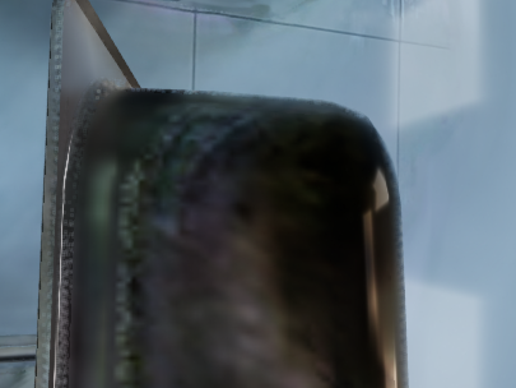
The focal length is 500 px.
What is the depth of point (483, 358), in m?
1.024
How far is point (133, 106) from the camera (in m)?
0.149
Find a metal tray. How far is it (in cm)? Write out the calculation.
Pixel: (200, 368)
Edges: (39, 276), (403, 276)
Size in the image = 403 - 39 = 364 px
Physical size ≈ 9.4 cm
Depth = focal length * physical size / size in the image = 500 * 9.4 / 364 = 12.9 cm
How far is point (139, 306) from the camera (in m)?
0.129
